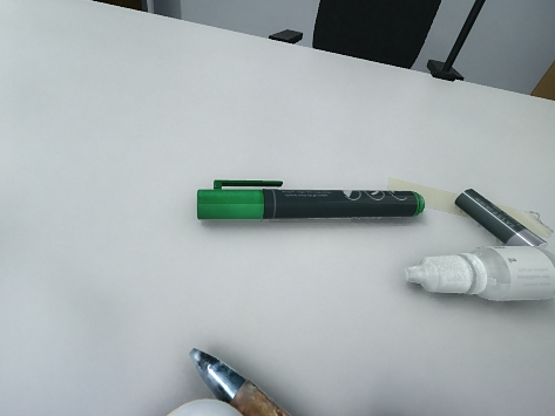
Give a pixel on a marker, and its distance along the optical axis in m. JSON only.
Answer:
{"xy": [277, 204], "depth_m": 0.138}

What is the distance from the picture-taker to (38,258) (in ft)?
0.358

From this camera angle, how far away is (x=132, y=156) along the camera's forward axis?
0.569ft

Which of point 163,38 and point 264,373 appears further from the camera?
point 163,38

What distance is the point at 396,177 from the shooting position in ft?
0.678

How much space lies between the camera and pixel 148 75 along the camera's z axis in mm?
294

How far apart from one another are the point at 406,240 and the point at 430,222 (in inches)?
1.14

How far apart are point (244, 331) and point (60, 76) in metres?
0.299

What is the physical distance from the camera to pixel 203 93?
0.279m

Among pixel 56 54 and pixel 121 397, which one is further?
pixel 56 54

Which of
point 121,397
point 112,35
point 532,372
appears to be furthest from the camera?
point 112,35

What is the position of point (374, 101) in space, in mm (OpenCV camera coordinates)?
(120, -133, 348)

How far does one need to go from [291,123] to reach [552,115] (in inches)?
17.51

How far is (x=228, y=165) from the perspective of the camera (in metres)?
0.183

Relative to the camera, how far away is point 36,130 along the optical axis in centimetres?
17.9

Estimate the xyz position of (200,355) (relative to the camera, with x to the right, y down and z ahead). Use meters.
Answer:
(-0.024, 0.045, 0.085)

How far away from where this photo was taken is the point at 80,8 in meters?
0.534

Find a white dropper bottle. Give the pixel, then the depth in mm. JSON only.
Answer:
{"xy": [535, 267], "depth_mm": 118}

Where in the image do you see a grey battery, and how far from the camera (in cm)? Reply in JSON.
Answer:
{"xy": [519, 236], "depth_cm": 15.5}

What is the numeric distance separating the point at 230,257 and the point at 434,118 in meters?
0.316
